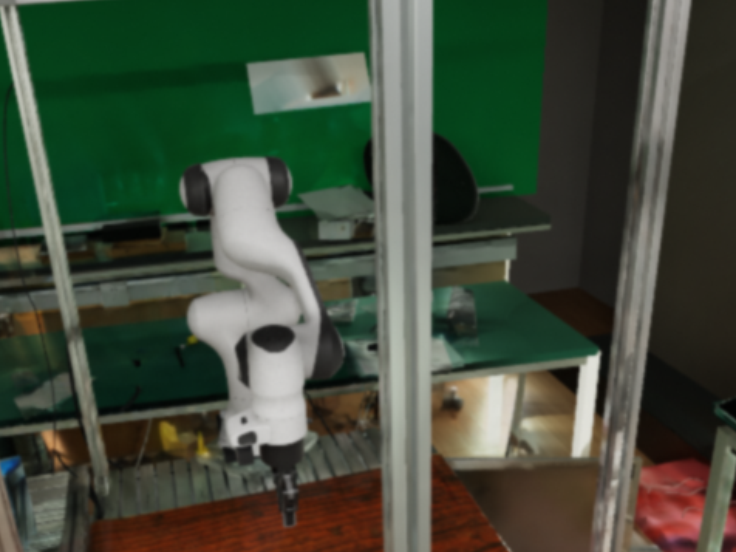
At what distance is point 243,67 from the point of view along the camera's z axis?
2459mm

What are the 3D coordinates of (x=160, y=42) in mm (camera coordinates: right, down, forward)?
(-641, -718, 2373)

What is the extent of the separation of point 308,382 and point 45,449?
3.367 feet

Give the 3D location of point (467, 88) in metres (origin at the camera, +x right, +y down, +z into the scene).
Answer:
(0.324, -0.618, 2.666)

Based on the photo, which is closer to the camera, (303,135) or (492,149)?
(303,135)

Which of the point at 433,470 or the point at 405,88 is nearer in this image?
the point at 405,88

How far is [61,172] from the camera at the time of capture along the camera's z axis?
2.416 metres

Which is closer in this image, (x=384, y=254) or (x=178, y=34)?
(x=384, y=254)

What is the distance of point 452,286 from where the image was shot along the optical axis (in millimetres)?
2886

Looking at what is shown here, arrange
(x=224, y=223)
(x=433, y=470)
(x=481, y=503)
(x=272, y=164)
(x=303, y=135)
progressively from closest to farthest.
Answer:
(x=224, y=223) → (x=272, y=164) → (x=433, y=470) → (x=481, y=503) → (x=303, y=135)

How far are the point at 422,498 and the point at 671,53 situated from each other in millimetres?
575

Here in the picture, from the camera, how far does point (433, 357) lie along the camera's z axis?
7.614 ft

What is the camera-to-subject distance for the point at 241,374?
1242 mm

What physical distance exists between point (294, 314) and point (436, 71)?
124.8cm

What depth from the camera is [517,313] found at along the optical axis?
2.636m

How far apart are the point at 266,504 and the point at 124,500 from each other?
1.068 feet

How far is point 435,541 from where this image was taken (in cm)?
152.2

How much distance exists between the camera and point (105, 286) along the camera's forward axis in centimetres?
250.5

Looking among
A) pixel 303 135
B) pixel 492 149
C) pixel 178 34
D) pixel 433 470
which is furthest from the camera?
pixel 492 149

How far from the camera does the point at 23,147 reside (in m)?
2.364

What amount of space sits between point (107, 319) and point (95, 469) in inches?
40.44

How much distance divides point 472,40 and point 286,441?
1799 mm

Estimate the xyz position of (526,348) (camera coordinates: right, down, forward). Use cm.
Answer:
(47.1, 22.1, 237.5)
